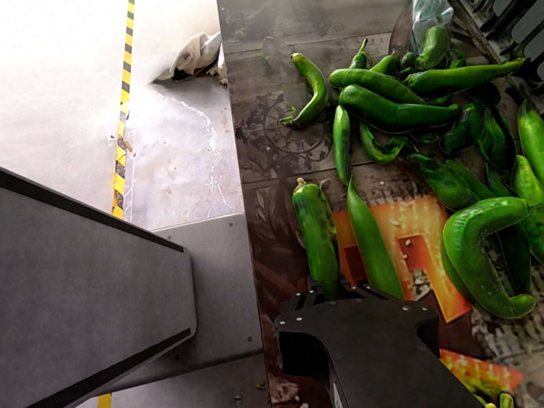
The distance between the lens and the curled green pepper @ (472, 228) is 199 millimeters.
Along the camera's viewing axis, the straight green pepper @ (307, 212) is 197 millimeters out.
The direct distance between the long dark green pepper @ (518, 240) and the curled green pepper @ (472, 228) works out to 45 millimeters.
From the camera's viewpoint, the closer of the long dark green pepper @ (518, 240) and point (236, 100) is the long dark green pepper @ (518, 240).
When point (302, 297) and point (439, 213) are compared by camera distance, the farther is point (439, 213).
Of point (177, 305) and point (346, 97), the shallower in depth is point (346, 97).
